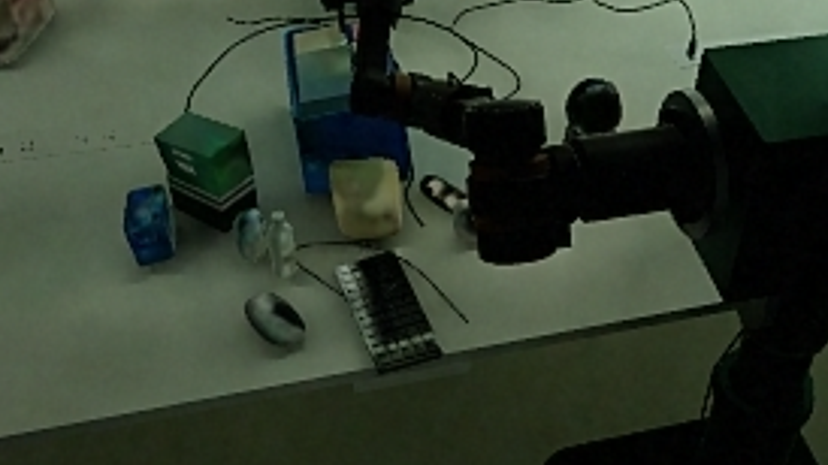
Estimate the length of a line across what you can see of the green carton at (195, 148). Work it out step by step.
Actual size ~ 14.5 cm
Opposite edges: (158, 132), (253, 173)
Size in the image = sqrt((253 - 158)**2 + (173 - 132)**2) = 103 px
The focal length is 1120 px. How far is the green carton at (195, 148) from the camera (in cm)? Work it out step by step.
Depth = focal length * actual size / size in the image = 1120 * 14.5 / 103 = 157.7 cm
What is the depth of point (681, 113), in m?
1.211
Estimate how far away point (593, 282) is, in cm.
166.3
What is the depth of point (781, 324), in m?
1.473
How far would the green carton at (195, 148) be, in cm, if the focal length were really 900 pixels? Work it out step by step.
Depth = focal length * actual size / size in the image = 900 * 14.5 / 103 = 126.7 cm
